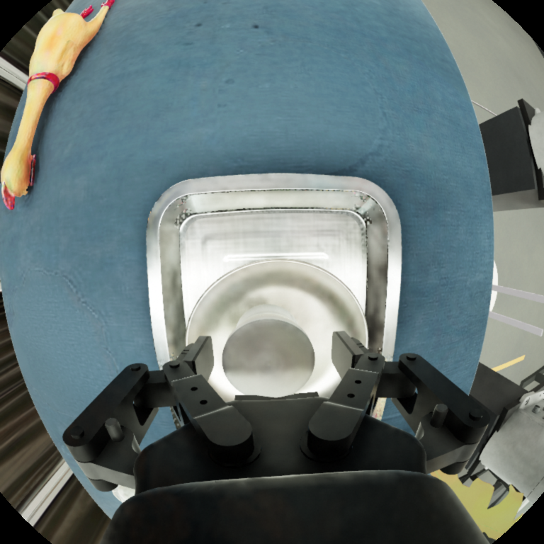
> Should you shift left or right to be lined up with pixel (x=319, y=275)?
Pixel (x=319, y=275)? right.
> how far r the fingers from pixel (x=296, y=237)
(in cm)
Roughly 7.9 cm.
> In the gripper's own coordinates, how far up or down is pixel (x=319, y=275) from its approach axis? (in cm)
Go 4.2 cm up.
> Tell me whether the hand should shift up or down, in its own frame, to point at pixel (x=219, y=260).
Move up.
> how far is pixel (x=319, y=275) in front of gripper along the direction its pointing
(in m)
0.023 m or so.
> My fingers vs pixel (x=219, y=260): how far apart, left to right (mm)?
Around 38 mm to the left.
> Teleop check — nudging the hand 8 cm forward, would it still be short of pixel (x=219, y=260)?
no
